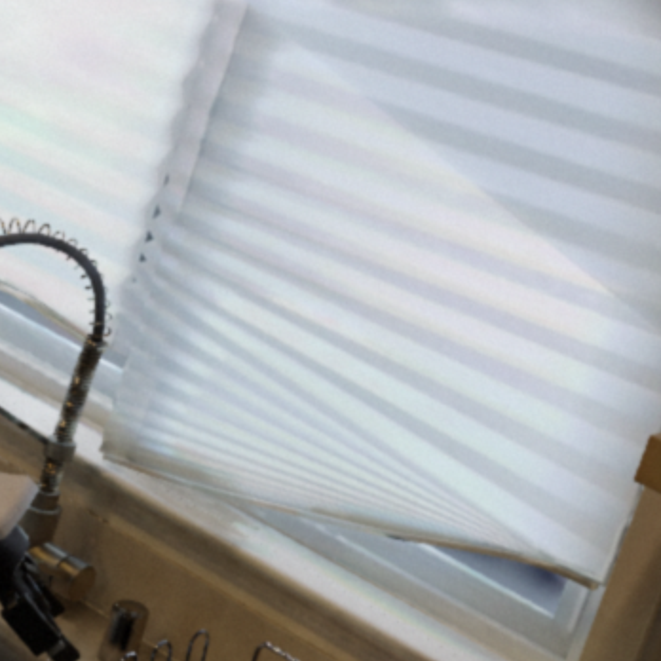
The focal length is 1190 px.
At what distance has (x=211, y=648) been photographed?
55.68 inches

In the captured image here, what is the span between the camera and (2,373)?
68.33 inches

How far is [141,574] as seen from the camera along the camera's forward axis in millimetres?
1471

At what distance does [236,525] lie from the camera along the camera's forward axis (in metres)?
1.441

